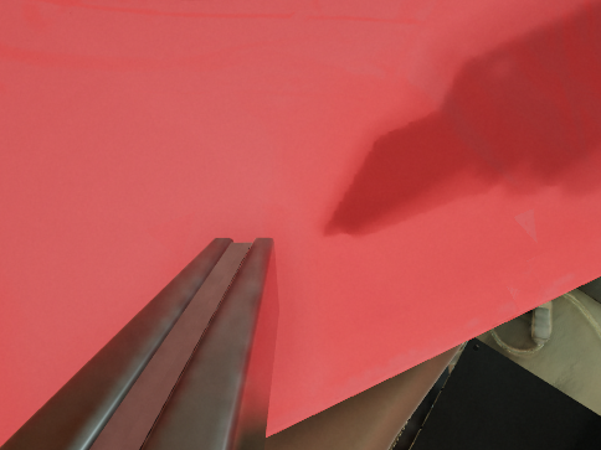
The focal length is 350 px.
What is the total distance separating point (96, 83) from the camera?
0.518ft

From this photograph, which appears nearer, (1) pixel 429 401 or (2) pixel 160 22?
(2) pixel 160 22

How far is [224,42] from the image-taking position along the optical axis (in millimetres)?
165

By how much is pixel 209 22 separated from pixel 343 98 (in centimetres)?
7.9

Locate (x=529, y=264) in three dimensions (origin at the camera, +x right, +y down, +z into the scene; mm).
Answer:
(71, 12, 101)

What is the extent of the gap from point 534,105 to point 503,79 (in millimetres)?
17

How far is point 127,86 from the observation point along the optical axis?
0.156 m

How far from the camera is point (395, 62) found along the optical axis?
0.492 ft

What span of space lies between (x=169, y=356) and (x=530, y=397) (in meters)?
0.777

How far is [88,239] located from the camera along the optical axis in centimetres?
12.0

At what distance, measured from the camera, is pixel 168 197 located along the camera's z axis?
0.125m

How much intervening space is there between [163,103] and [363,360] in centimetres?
12.4

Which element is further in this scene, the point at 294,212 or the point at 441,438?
the point at 441,438

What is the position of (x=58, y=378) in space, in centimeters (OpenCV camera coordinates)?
(-6.5, 4.2, 9.9)

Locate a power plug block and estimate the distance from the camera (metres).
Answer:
(542,335), 0.912 metres

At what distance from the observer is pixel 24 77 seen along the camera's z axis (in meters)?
0.163

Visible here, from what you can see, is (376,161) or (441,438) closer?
(376,161)

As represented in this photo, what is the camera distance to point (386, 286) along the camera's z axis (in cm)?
10.2
